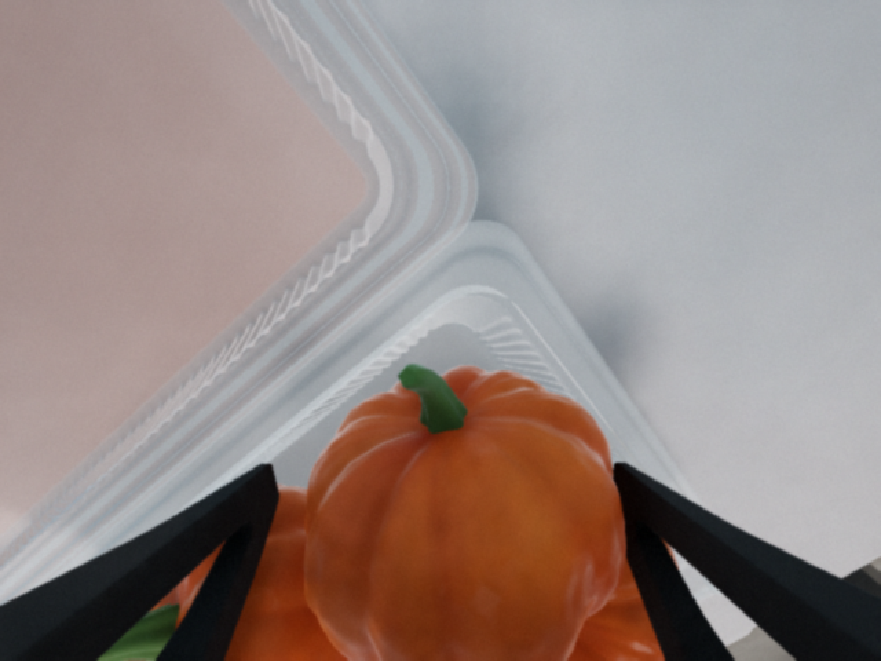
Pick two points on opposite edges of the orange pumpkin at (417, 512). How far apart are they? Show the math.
Actual span ~ 7.5 cm
Edge pixels: (305, 512), (621, 512)
Apparent span = 621 - 305 = 316 px
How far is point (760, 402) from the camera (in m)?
0.170
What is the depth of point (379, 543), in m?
0.069
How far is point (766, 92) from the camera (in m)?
0.114
